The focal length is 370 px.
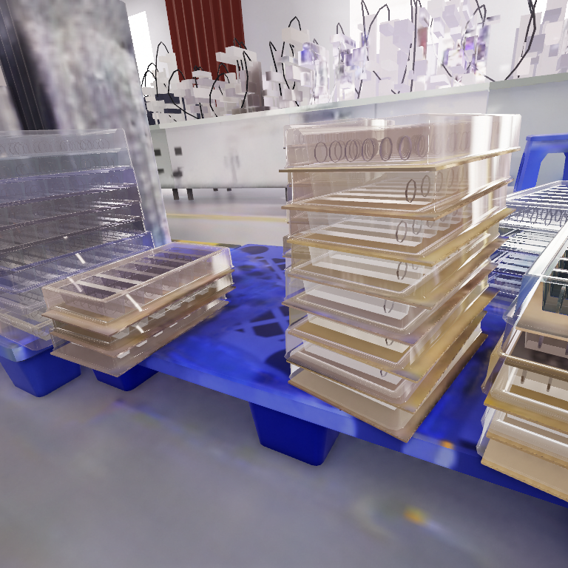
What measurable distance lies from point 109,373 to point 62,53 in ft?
3.388

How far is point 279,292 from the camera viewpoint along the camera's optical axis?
961 mm

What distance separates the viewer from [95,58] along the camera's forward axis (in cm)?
119.5

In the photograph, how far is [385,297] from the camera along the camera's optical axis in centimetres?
42.2

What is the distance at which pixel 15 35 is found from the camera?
3.427ft

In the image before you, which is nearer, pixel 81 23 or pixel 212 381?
pixel 212 381

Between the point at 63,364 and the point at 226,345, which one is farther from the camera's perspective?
the point at 63,364

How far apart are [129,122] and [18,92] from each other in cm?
32.5

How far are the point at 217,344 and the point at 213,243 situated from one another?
83.7 cm

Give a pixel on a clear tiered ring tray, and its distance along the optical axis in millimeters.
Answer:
(41,183), 731 millimeters

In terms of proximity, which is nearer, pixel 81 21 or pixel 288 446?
pixel 288 446

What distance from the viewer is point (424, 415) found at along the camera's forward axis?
0.502 m

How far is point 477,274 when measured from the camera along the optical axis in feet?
1.954

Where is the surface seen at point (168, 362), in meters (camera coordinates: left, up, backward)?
(0.219, -0.149, -0.693)

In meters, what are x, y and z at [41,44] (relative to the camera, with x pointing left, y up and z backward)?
(0.700, 0.691, -1.059)

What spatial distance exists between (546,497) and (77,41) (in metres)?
1.550

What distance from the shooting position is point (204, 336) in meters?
0.766

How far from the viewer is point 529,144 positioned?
194.0 cm
